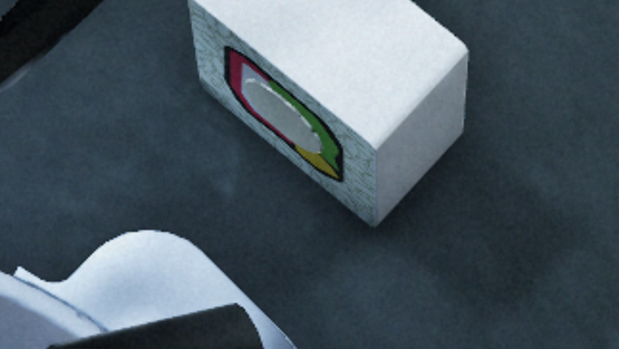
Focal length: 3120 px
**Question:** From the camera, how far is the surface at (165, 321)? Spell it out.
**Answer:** Thirty-four centimetres

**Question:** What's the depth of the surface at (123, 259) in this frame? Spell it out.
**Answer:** Forty-four centimetres

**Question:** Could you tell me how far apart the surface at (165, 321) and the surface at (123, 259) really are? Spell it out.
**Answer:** Ten centimetres

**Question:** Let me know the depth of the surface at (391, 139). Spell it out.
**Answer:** Forty-six centimetres

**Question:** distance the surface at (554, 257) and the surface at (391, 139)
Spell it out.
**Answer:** Four centimetres

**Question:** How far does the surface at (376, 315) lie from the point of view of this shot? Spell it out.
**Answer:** Forty-nine centimetres

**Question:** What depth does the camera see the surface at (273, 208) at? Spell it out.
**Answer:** Forty-nine centimetres

